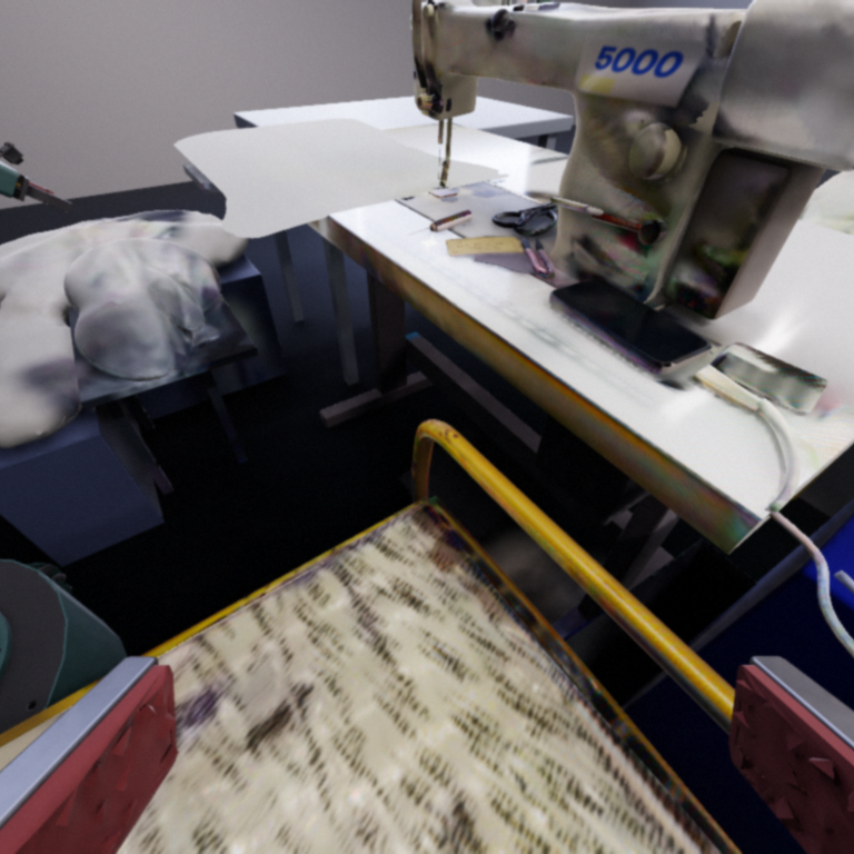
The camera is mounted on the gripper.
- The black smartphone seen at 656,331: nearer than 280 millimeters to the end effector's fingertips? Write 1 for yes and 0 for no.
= 0
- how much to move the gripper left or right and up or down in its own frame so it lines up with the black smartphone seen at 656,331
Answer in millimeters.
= 196 to the right / 91 up
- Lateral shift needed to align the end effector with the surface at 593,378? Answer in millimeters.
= 131 to the right
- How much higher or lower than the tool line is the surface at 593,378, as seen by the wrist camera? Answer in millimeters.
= 51 up
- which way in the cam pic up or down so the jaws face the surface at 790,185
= up
